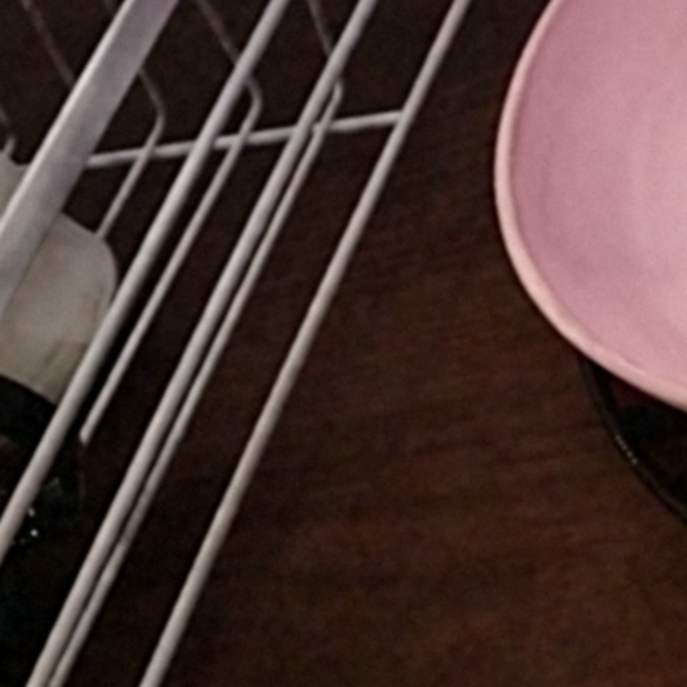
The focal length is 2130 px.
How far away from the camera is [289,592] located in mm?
464

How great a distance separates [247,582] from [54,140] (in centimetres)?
12.1

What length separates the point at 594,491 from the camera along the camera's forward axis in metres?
0.43

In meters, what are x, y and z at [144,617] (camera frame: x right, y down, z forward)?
(-0.045, 0.061, 0.484)

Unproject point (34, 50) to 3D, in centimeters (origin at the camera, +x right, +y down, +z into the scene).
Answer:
(-10.2, -9.7, 69.7)

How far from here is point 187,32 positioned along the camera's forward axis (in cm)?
64.9

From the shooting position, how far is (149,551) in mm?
498

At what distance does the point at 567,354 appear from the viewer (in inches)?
18.31

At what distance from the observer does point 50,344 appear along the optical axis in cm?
49.7

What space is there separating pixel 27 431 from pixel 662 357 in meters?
0.14

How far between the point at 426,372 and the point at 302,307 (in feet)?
0.17

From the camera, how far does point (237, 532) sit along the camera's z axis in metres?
0.49

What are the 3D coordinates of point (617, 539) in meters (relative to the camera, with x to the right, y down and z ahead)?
(0.054, 0.038, 0.423)

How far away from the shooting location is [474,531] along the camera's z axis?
0.45 meters

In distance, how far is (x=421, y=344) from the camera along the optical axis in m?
0.49
